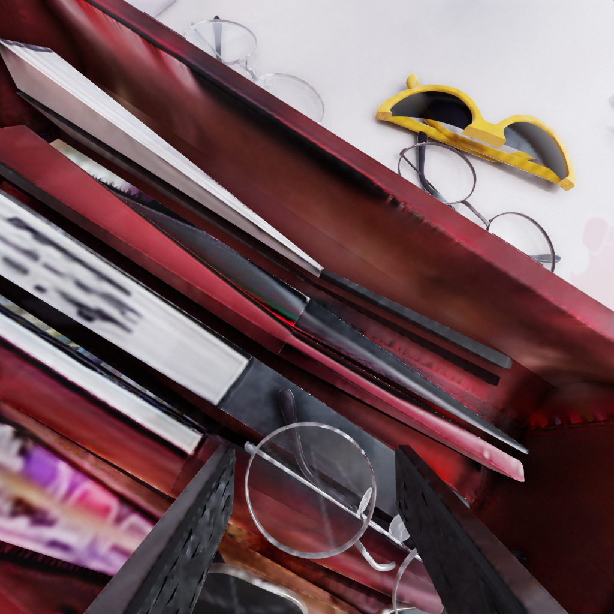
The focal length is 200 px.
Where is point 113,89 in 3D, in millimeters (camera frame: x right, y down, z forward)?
(-128, -145, 135)

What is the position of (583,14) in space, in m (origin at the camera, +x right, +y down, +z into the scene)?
(0.221, -0.233, 0.162)

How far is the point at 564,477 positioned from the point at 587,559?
0.092 feet

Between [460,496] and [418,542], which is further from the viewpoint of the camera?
[460,496]

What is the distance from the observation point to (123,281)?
9.1cm

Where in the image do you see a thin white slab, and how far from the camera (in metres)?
[106,117], 0.105 metres

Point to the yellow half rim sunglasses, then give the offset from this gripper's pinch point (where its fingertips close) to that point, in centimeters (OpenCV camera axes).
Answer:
[416,101], offset (7.4, -21.1, 6.6)

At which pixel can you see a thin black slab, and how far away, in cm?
[229, 259], 11.7 cm

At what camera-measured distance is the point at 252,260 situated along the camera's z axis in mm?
130

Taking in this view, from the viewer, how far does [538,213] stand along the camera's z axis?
14.6 centimetres

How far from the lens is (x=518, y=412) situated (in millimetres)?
122

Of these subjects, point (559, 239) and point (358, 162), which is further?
point (559, 239)

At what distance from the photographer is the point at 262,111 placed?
8.7 centimetres

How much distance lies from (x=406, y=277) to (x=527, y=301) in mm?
52

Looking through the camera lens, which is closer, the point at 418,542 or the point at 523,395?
the point at 418,542

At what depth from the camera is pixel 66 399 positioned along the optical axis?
0.08 meters

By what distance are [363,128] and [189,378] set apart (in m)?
0.20

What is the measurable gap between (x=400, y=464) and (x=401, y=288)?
0.09 m

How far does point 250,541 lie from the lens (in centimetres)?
10.3

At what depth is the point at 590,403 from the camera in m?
0.10
